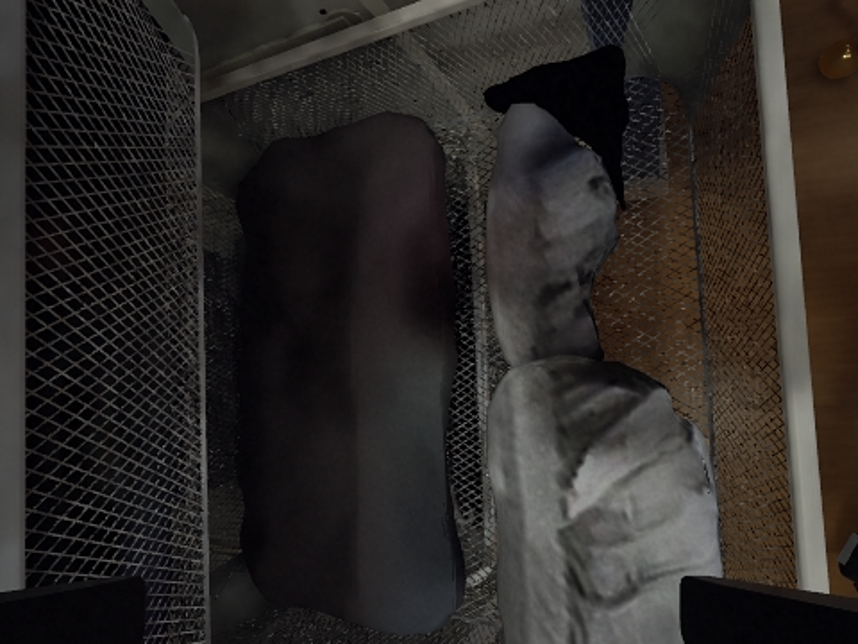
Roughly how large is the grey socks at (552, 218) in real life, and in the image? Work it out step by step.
True size ≈ 15.3 cm
Endpoints: (552, 116), (552, 355)
Size in the image = 355 - 116 = 239 px
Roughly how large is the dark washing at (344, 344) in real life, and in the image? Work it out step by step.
True size ≈ 37.6 cm
Endpoints: (336, 127), (355, 624)
Size in the image = √((355 - 336)² + (624 - 127)²) = 497 px
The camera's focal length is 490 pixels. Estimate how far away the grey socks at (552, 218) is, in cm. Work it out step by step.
Depth = focal length · true size / size in the image = 490 · 15.3 / 239 = 31.4 cm
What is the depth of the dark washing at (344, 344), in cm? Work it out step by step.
Depth = focal length · true size / size in the image = 490 · 37.6 / 497 = 37.1 cm
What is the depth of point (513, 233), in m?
0.315
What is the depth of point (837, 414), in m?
0.693
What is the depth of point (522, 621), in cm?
29.0
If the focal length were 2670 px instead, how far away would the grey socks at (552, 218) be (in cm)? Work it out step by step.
Depth = focal length · true size / size in the image = 2670 · 15.3 / 239 = 170.9 cm
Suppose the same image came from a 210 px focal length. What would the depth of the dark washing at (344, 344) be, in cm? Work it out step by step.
Depth = focal length · true size / size in the image = 210 · 37.6 / 497 = 15.9 cm
